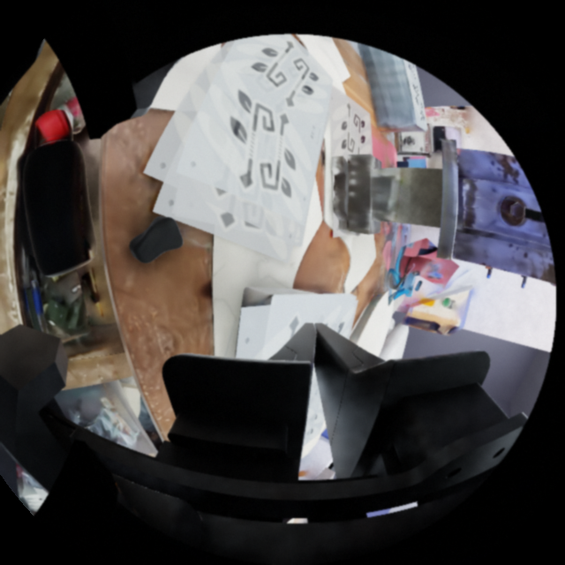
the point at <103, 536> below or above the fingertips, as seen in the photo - Below.
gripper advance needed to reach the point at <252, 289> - 80 mm.
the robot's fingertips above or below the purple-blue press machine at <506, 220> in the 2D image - Below.
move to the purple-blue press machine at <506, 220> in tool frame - 202 mm to the right; 72 mm up; 68 mm forward.
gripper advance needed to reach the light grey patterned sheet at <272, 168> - 98 mm.
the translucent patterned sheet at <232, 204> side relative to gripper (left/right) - Left.
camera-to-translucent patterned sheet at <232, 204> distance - 164 mm.
